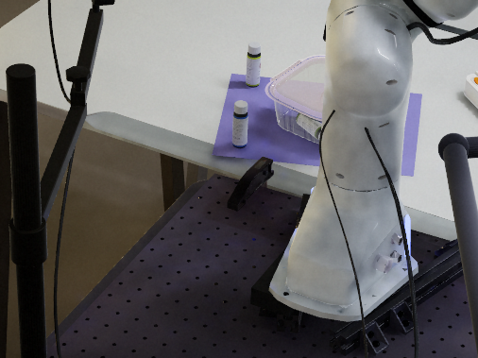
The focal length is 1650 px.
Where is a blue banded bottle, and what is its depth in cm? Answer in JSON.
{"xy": [242, 119], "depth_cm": 262.0}
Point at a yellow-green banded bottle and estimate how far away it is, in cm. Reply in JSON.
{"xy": [256, 57], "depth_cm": 278.0}
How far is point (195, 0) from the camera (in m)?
3.069
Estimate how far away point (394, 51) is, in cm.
201.1
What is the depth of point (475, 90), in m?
2.787
